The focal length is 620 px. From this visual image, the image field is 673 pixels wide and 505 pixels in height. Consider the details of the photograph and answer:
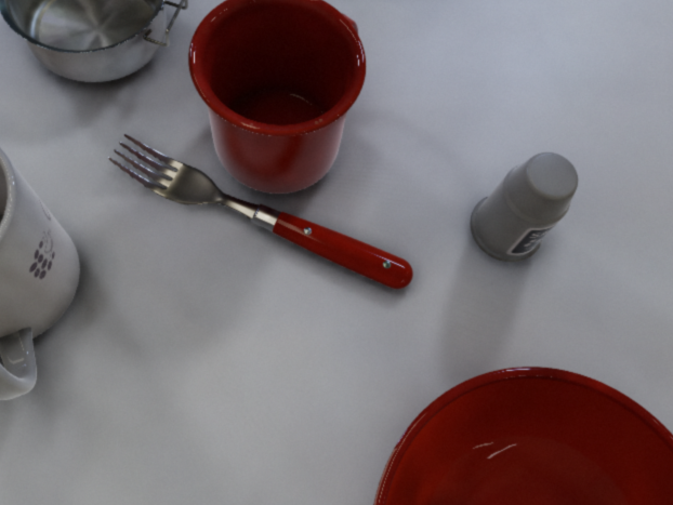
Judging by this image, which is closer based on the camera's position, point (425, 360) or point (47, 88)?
point (425, 360)

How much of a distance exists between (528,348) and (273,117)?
21.3 cm

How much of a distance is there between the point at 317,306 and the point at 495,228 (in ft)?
0.370

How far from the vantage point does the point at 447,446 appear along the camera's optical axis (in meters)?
0.320

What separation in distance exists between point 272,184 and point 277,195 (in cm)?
1.7

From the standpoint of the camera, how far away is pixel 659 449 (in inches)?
11.77

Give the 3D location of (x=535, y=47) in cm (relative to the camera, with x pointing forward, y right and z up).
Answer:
(44.5, 14.2, 14.7)

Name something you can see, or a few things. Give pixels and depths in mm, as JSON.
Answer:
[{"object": "grey shaker", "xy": [522, 211], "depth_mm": 334}, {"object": "red mug", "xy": [300, 94], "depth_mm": 407}, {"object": "fork", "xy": [284, 224], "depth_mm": 365}]

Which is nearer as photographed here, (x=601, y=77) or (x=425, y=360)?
(x=425, y=360)

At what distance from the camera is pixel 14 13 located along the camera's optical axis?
0.383 m

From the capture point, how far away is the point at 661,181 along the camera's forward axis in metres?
0.414

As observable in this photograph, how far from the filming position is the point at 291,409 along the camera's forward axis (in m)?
0.337

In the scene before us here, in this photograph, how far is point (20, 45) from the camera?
404 millimetres

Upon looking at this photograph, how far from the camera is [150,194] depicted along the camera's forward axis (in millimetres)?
375

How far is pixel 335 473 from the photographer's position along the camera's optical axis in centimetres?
32.8

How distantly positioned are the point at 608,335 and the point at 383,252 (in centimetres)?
14.4

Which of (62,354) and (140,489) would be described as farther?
(62,354)

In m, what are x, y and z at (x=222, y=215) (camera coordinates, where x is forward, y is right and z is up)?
(0.375, -0.069, 0.022)
